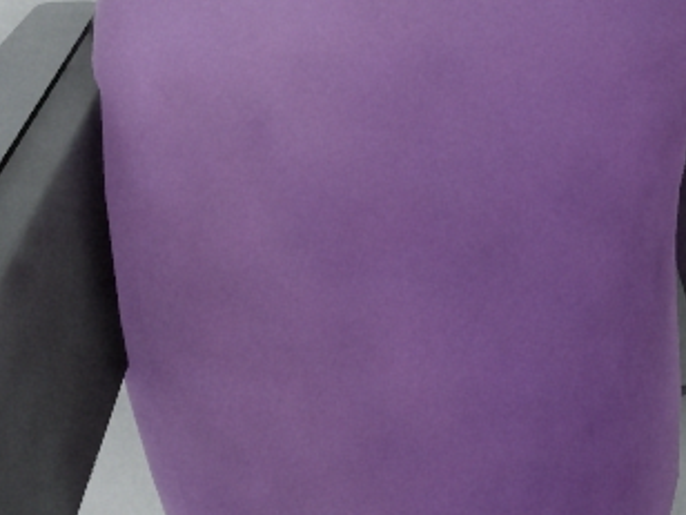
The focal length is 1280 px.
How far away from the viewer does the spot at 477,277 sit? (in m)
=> 0.069 m
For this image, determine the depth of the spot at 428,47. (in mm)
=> 64 mm
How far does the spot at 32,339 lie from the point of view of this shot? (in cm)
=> 6.4 cm
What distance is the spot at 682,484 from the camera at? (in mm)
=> 119 mm
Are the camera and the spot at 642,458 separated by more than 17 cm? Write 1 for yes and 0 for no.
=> 0
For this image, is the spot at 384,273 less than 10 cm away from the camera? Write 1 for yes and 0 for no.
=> 1
